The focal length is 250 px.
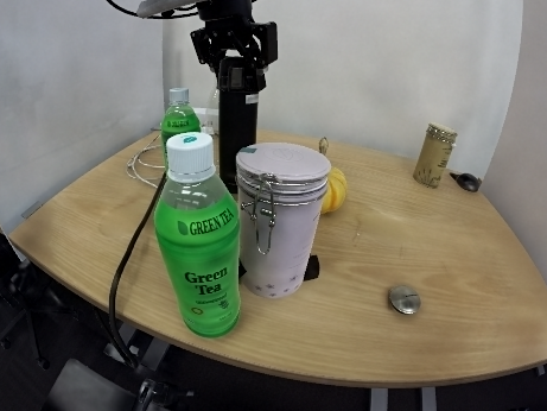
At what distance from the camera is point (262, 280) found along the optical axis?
27.1 centimetres

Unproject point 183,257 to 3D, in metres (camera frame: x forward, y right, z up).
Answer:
(0.156, -0.061, -0.035)

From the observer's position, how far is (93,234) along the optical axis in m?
0.338

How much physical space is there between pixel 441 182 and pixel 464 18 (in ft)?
2.102

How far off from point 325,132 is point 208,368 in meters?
1.083

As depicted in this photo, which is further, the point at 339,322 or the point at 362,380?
the point at 339,322

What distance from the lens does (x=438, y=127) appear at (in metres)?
0.517

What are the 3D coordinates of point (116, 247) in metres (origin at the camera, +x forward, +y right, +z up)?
(0.325, -0.244, -0.067)

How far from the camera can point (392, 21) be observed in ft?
1.996

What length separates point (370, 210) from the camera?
47.2 centimetres

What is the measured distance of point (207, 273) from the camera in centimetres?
16.9

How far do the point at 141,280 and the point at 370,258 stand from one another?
33.9cm

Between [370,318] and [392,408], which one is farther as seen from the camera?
[392,408]

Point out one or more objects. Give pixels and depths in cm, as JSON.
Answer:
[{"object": "small round silver lid", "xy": [401, 296], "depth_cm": 28.5}, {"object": "green bottle", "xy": [202, 292], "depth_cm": 18.1}, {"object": "olive green canister", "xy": [444, 138], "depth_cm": 51.5}, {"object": "white canister", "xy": [296, 178], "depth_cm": 19.5}, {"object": "black cable", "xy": [112, 295], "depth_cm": 23.4}]

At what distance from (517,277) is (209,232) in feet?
1.966

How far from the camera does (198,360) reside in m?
0.882

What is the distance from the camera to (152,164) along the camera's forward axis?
55.9 cm

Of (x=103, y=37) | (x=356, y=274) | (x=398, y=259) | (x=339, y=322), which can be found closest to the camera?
(x=339, y=322)
